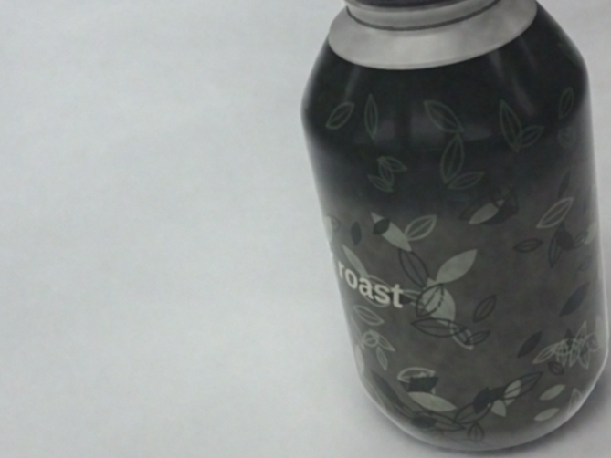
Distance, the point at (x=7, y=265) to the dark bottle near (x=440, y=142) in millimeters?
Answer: ~214 millimeters
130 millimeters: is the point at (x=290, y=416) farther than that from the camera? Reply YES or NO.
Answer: YES
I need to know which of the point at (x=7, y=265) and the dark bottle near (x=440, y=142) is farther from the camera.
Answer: I'd go with the point at (x=7, y=265).
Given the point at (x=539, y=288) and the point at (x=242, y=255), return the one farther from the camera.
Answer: The point at (x=242, y=255), by depth.
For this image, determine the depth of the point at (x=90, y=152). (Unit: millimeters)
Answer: 473 millimeters or so.
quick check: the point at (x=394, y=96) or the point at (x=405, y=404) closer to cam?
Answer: Pretty sure it's the point at (x=394, y=96).
